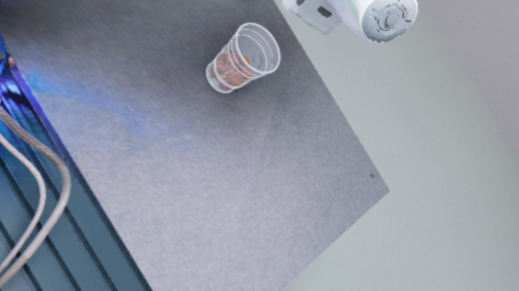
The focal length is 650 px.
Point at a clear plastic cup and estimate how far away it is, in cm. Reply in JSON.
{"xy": [233, 73], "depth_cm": 113.3}
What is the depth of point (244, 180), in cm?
115.1
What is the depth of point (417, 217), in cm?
267.7
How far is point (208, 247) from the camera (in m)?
1.048
